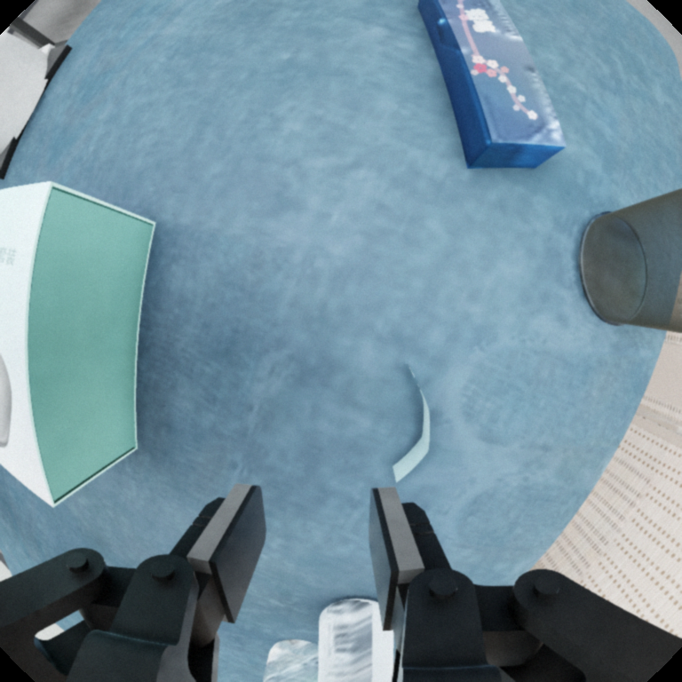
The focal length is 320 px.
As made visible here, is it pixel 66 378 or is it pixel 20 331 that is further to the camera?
pixel 66 378

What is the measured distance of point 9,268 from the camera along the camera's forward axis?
0.278 ft

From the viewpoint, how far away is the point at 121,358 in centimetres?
16.7

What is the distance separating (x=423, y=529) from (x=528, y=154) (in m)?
0.19

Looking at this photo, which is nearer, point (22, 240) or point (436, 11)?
point (22, 240)

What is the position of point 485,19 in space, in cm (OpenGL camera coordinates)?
(9.3, 20.7, -11.1)

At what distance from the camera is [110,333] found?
0.501 ft

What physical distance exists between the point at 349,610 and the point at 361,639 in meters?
0.03

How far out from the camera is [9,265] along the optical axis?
0.277 ft

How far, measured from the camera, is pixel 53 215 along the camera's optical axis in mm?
90

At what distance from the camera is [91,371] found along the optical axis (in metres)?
0.14

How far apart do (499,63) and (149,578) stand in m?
0.26

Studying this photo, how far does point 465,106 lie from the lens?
13.9 cm

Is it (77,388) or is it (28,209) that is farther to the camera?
(77,388)

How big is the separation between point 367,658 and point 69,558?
22.7 cm

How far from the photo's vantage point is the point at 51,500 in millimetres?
102

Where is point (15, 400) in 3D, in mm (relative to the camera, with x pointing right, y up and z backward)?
(-158, -29, -93)

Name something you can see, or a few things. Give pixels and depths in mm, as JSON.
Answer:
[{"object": "paper strip", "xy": [410, 461], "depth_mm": 177}, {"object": "dark blue box", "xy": [492, 70], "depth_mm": 118}]
